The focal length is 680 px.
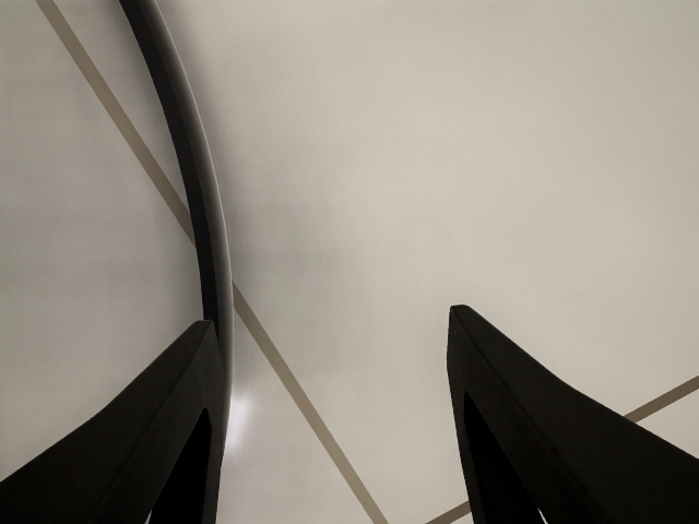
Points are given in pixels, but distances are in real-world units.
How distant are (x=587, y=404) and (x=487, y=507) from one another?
3.1 centimetres

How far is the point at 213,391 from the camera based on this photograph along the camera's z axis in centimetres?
10.9

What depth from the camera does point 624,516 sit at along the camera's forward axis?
0.055 meters

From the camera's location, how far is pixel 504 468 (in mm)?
100

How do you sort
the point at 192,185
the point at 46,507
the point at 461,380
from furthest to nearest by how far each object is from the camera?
the point at 192,185
the point at 461,380
the point at 46,507

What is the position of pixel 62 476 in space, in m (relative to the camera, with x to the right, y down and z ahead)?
(-0.028, 0.021, 0.066)

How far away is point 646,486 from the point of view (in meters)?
0.059

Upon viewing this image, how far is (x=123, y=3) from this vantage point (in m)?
0.127

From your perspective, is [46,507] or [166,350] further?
[166,350]

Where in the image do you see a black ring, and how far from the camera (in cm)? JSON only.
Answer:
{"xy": [213, 276], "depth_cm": 13.7}

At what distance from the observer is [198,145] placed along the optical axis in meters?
0.134

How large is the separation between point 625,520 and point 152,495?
0.163ft

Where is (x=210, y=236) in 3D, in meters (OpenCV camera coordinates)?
(-0.028, -0.005, 0.136)

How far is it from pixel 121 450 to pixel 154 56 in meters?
0.084

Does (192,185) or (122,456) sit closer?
(122,456)

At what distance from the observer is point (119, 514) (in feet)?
0.217

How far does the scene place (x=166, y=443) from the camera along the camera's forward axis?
8.2cm
